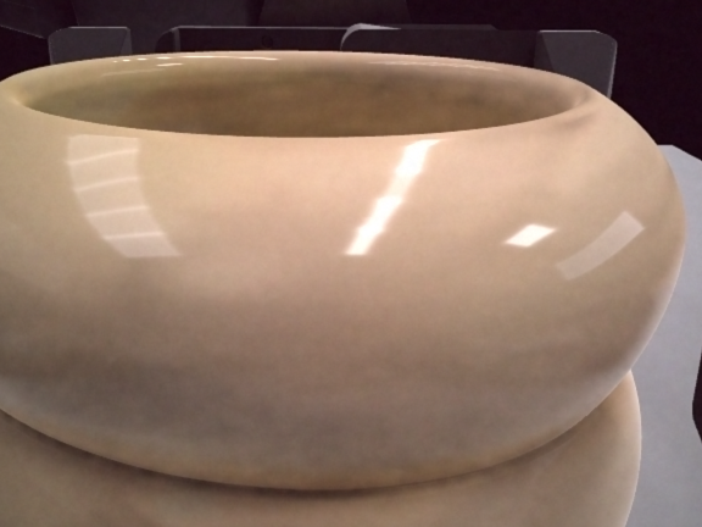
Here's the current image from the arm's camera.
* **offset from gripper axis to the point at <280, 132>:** left: 0.006 m and up: 0.013 m
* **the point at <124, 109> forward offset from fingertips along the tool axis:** 0.052 m
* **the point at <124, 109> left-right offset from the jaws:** left: 0.031 m
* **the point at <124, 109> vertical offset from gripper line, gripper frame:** up: 0.021 m
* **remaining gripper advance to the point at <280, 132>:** 0.072 m
